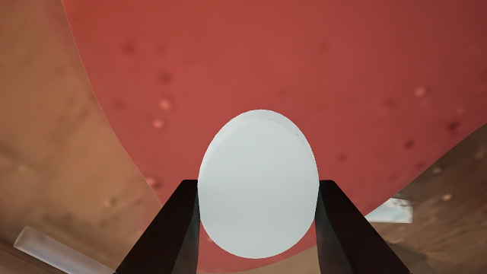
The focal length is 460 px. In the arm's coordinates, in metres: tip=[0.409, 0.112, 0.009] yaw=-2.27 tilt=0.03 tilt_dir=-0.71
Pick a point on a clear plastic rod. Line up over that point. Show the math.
Clear plastic rod: at (42, 252)
Where the gripper would land: (252, 166)
Offset right in the image ~ -0.074 m
Offset up in the image ~ -0.046 m
Image right, in the arm's axes = (cos(yaw), sin(yaw)) = (cos(-2.27), sin(-2.27)) = (-0.644, -0.765)
Image up, in the arm's axes = (-sin(yaw), cos(yaw)) = (0.765, -0.644)
Move = offset right * image right + offset up * image up = -0.074 * (-0.644, -0.765) + (-0.046) * (0.765, -0.644) = (0.012, 0.086) m
Goal = tip + move = (0.409, 0.112) + (0.012, 0.086) = (0.421, 0.198) m
Distance to move = sqrt(0.012**2 + 0.086**2) = 0.087 m
Lined up to begin with (within 0.02 m)? 0.087 >= 0.02, so no
